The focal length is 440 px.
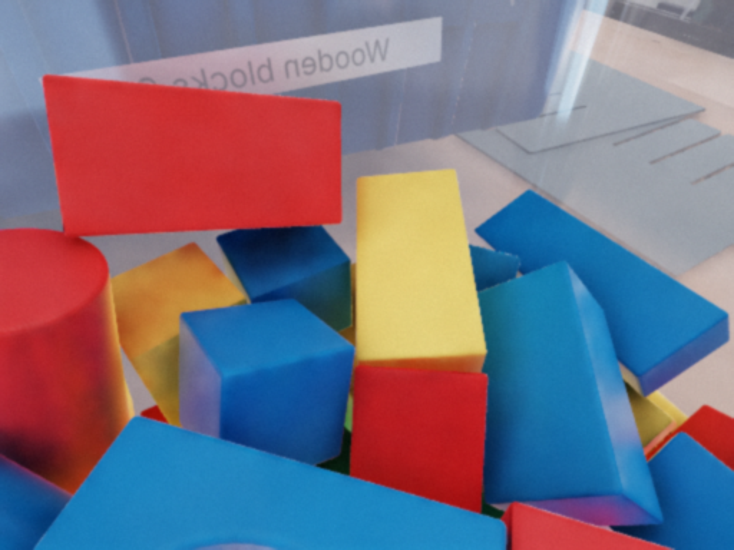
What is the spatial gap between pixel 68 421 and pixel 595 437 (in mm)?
99

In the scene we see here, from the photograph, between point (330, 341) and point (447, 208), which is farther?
point (447, 208)

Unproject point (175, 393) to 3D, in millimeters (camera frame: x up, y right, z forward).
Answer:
(-28, -46, 106)

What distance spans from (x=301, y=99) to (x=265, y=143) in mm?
13

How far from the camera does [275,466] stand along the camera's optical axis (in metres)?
0.061

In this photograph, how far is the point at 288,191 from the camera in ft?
0.317

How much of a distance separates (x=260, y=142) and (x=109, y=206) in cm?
3.1

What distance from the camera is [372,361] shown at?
3.70 inches

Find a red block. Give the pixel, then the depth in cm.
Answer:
[275,169], 9.4 cm

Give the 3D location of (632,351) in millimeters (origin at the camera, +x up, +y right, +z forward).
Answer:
(-20, 71, 117)

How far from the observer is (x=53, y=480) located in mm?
88

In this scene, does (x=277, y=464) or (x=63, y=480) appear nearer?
(x=277, y=464)

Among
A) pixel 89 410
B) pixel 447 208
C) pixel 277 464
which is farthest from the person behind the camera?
pixel 447 208

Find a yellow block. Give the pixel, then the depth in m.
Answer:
[427, 311], 0.098 m

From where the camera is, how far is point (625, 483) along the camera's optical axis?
82 mm

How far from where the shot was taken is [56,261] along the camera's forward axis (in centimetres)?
7.7

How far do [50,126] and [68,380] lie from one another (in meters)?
0.043

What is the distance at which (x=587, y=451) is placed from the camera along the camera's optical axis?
86mm

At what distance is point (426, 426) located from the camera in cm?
9.1
